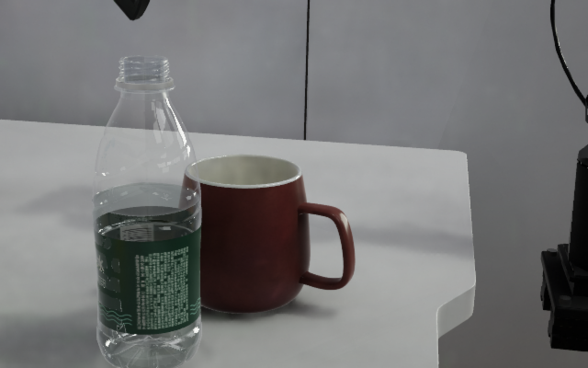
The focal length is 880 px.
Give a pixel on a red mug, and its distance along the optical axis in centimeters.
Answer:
(253, 271), 55.9 centimeters

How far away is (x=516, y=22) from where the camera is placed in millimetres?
1022

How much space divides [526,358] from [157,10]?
0.643 meters

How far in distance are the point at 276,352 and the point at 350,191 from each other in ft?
1.110

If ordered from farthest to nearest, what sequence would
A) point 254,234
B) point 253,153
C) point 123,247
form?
point 253,153
point 254,234
point 123,247

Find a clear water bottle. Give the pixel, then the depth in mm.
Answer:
(167, 215), 470 mm

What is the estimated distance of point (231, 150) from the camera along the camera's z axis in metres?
0.987

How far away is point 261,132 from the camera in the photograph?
1070 mm

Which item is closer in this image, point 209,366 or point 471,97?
point 209,366

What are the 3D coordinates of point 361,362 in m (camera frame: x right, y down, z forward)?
(0.040, 0.105, 0.519)

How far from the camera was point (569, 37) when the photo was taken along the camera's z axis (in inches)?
40.43

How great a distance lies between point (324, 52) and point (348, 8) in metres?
0.058

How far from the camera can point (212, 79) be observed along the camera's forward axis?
41.80 inches

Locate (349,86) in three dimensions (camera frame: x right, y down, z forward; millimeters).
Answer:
(66, -116, 1044)

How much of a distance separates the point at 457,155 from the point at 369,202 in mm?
217

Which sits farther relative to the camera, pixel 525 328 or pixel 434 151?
pixel 525 328

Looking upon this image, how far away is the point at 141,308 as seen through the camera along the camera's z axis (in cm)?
48.2

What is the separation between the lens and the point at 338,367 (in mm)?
513

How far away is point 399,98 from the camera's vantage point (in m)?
1.048
